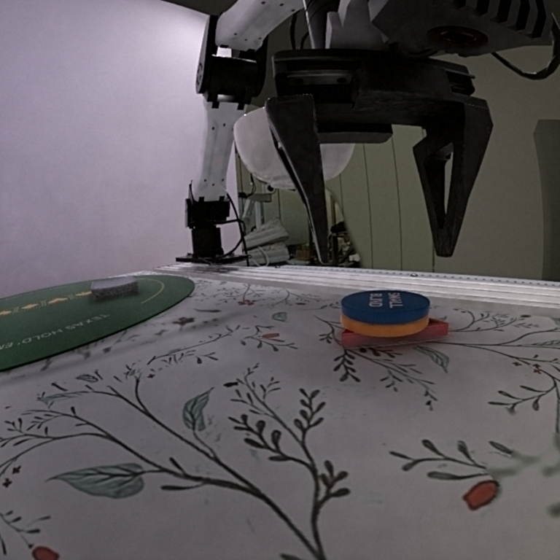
(1) Is the surface at 143,366 nearer the camera than the surface at 415,14, or is it the reverse?
Solution: The surface at 415,14.
(2) distance the blue small blind button near 385,302 and the orange big blind button near 346,323
Measure in m.
Solution: 0.023 meters.
(3) Estimate the camera's range to the blue small blind button near 385,302. Measure in m.
Solution: 0.134 meters.
(4) Give me the depth of the orange big blind button near 346,323. Measure in m.
Solution: 0.134 meters.
(5) How far back from the surface at 336,442 is the surface at 506,295 along the optical axis (m)?
Solution: 0.124 meters.
(6) What's the camera's distance to the surface at 111,403 (m)?
Solution: 0.087 meters.
(7) distance from camera to the surface at 138,320 (m)?
Solution: 0.192 meters.
